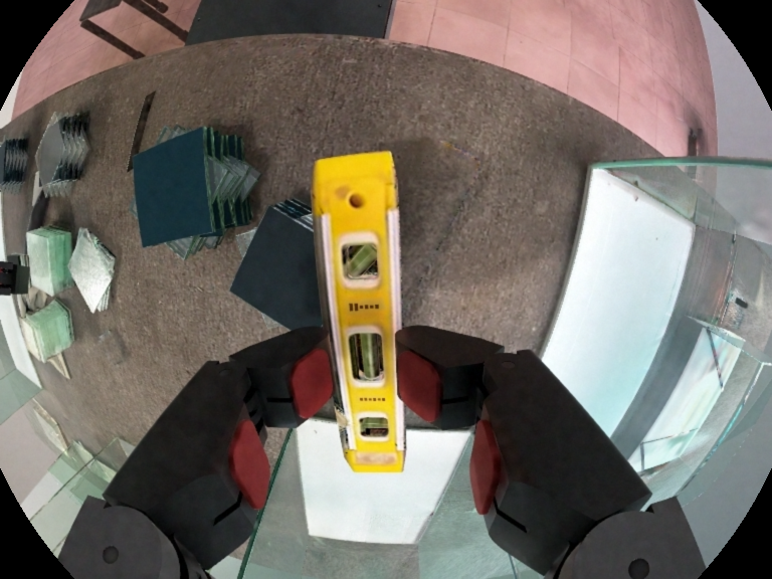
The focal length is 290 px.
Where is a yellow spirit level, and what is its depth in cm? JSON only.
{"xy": [366, 422], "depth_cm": 18.5}
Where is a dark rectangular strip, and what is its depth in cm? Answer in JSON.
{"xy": [145, 112], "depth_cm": 22.0}
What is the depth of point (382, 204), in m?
0.141
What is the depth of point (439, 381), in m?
0.124
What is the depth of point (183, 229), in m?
0.195
